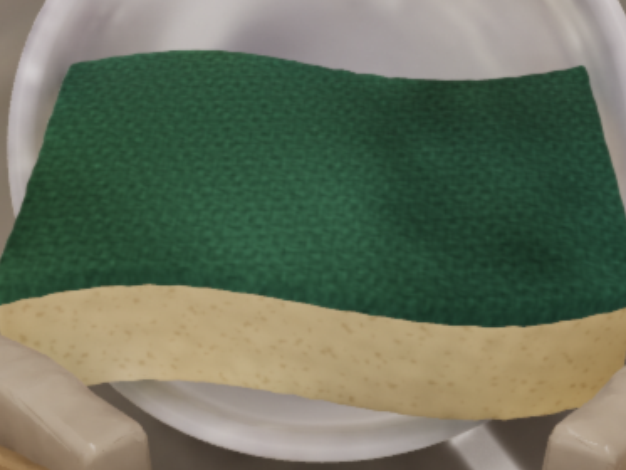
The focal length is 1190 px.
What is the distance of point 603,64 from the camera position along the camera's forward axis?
0.790 feet

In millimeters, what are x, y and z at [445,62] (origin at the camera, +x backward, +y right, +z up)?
(-288, 32, 42)

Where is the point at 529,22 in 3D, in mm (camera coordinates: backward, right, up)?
(-262, 48, 47)

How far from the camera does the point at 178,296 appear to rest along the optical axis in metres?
0.203

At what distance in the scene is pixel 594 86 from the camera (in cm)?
24.7

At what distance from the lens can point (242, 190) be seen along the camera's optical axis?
21.4 centimetres

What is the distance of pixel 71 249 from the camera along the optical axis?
7.89 inches

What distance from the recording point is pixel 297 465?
0.293 metres

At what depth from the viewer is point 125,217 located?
0.680 ft

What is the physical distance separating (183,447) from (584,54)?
13.5 centimetres

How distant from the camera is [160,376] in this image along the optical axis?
0.215 meters

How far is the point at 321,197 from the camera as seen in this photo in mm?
213

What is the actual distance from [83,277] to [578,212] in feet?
0.286

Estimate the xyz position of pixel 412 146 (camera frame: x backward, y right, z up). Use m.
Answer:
(-0.226, 0.019, 0.017)

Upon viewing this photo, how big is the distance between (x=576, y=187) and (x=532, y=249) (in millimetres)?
20

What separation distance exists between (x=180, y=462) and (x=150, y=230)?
0.348 ft
